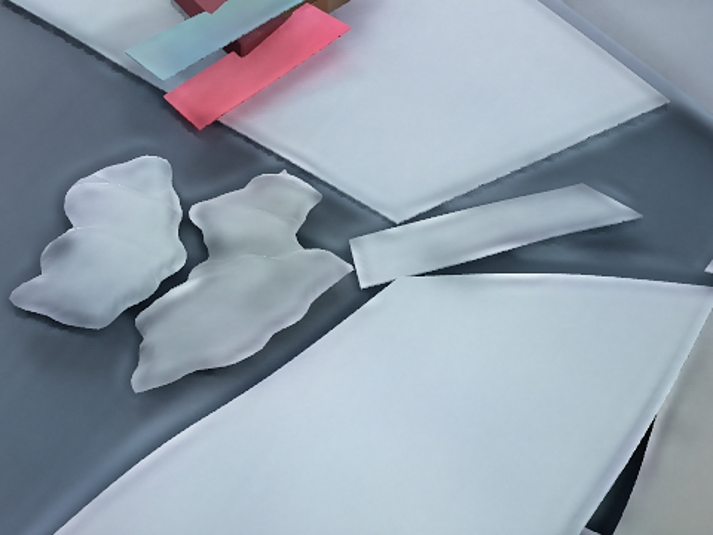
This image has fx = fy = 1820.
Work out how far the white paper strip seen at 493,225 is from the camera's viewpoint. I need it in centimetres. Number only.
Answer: 54.7
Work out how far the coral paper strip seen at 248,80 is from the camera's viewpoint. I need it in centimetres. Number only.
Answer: 61.4
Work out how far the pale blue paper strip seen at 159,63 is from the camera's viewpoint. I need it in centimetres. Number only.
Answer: 61.0
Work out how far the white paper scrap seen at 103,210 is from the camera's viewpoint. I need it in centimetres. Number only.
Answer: 53.1
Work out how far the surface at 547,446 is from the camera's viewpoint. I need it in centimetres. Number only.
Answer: 43.8
